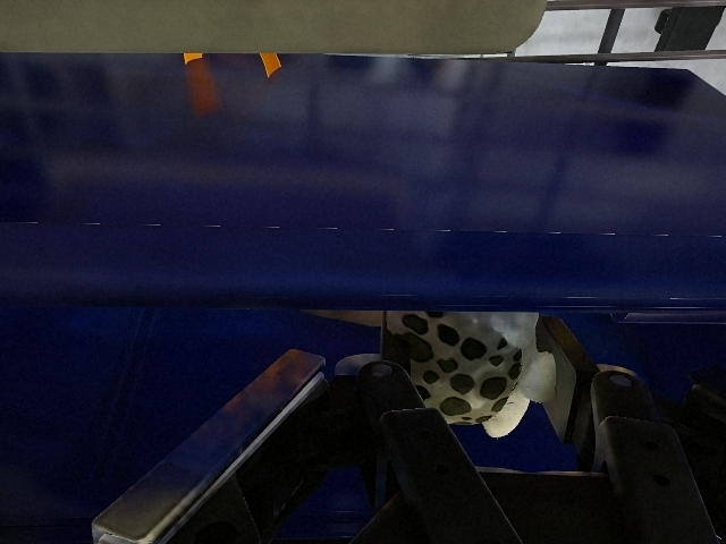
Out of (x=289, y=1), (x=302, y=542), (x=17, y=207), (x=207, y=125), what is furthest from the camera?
(x=302, y=542)

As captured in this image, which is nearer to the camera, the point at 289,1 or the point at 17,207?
the point at 289,1

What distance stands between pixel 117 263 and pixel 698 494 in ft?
0.335

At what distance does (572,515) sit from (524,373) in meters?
0.067

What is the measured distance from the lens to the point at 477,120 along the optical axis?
0.157 meters

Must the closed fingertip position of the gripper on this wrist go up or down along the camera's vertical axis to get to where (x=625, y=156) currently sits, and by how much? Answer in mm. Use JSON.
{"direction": "up", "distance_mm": 53}

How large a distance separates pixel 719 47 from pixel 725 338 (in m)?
1.018

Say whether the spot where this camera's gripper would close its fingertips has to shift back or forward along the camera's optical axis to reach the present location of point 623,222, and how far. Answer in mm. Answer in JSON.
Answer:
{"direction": "back", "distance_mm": 47}

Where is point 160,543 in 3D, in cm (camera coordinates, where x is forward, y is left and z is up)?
(7.4, 2.9, -3.9)

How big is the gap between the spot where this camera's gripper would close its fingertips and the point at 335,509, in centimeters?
7.8

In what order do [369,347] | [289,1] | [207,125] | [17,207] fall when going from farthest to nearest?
[369,347], [207,125], [17,207], [289,1]

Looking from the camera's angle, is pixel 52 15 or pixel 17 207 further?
pixel 17 207

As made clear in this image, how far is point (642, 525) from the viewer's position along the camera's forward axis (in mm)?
75

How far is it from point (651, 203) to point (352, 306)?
0.084 metres

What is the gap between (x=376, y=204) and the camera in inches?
4.80

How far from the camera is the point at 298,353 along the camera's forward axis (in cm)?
11.9

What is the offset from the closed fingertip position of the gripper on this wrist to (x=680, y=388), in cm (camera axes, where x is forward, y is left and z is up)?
(4.2, -9.5, -2.5)

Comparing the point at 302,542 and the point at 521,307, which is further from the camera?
the point at 302,542

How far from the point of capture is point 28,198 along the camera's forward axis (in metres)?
0.117

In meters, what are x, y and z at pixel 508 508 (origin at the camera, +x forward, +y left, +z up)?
(0.086, -0.024, -0.039)

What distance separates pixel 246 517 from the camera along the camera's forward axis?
8.0 cm

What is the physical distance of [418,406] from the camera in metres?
0.108

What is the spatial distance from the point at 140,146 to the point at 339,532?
14.2cm

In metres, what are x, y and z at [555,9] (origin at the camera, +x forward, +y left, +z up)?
(0.188, -0.069, 0.095)

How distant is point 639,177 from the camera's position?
0.137 meters

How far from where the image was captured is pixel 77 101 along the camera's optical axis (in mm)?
153

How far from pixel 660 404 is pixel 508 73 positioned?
122 mm
